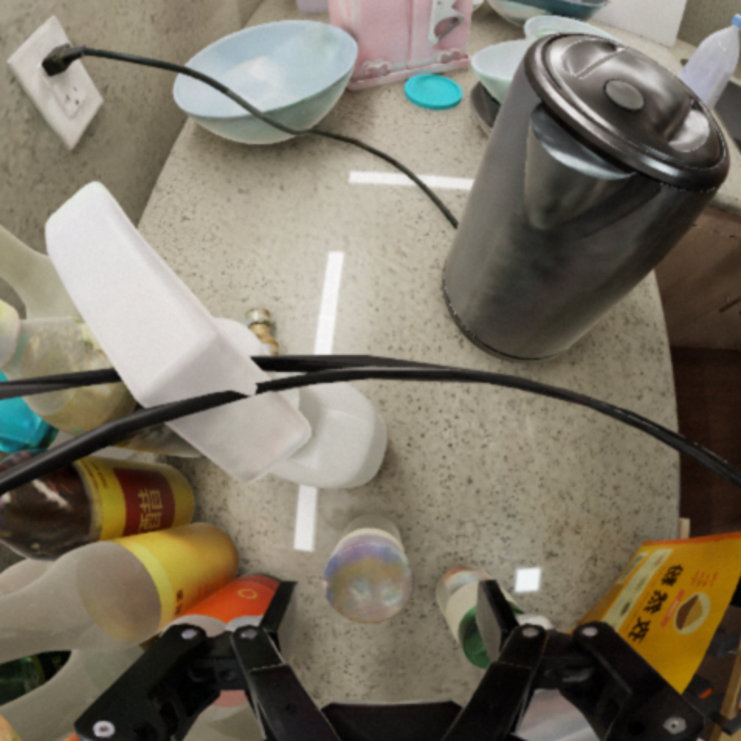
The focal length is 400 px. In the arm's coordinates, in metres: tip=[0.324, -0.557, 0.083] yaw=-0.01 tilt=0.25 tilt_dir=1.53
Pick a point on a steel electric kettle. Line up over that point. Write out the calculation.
Steel electric kettle: at (526, 241)
Spot straight below the gripper: (387, 575)
Error right in the picture ≈ 0.075 m
Error up in the picture ≈ 0.173 m
Picture right, in the arm's axes = (cos(yaw), sin(yaw)) = (cos(-0.01), sin(-0.01)) = (1.000, -0.010)
Picture up, in the arm's axes = (-sin(yaw), cos(yaw)) = (0.010, 1.000)
Move = error right × picture right + error up × picture up = 0.075 × (1.000, -0.010) + 0.173 × (0.010, 1.000) = (0.077, 0.172) m
New position = tip + move = (0.324, -0.557) + (0.077, 0.172) = (0.401, -0.385) m
Distance to move = √(0.077² + 0.172²) = 0.188 m
Already lined up (within 0.02 m)? 0.188 ≥ 0.02, so no
